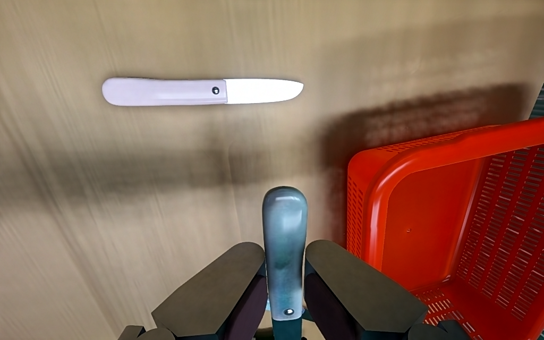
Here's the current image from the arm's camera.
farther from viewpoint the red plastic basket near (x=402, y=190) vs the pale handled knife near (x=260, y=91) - the red plastic basket
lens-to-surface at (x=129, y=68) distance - 17.9 centimeters
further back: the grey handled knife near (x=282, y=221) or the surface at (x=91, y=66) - the surface at (x=91, y=66)
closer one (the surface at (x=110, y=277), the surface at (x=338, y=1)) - the surface at (x=338, y=1)
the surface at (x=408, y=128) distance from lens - 24.9 centimeters
